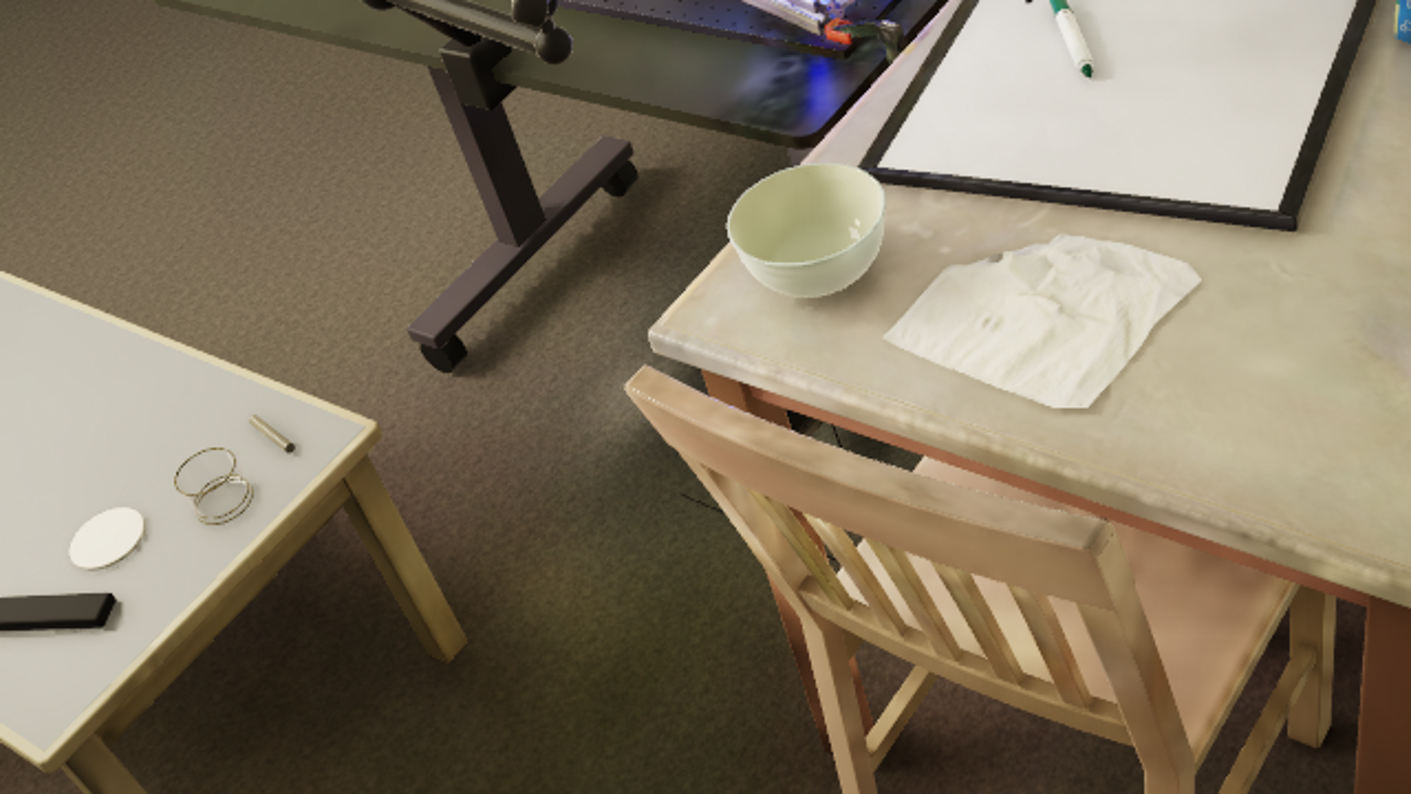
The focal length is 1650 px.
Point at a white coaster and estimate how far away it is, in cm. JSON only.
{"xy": [128, 530], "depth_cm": 204.1}
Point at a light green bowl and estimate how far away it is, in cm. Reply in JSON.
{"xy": [819, 223], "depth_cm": 162.6}
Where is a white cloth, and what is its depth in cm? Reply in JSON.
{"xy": [1048, 314], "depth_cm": 147.4}
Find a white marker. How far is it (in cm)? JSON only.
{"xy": [1083, 51], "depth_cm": 170.9}
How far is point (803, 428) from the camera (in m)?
2.391
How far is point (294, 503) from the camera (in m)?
2.015
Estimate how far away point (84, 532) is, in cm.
205.7
